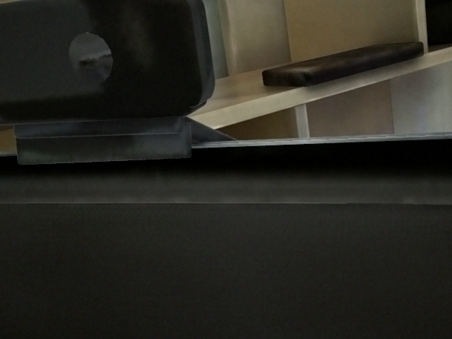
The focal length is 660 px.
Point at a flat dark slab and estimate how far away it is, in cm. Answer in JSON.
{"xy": [284, 73], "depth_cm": 68.4}
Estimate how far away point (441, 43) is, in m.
0.832
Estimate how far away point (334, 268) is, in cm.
17.6
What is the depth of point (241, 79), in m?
0.820
